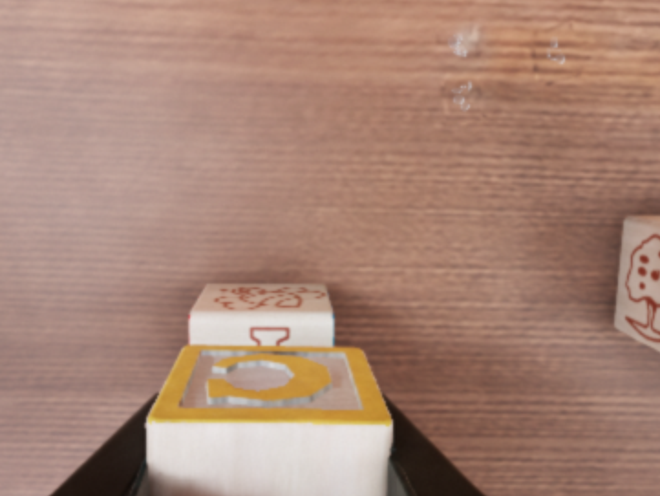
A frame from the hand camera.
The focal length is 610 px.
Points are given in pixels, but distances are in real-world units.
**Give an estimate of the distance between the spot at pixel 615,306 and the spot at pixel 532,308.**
About 22 millimetres, straight-line.

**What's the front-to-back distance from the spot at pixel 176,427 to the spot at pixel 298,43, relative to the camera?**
The gap is 74 millimetres.

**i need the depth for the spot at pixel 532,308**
It's roughly 159 millimetres from the lens.

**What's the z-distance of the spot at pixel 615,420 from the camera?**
Roughly 166 millimetres.

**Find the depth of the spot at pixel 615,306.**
160 millimetres or so.

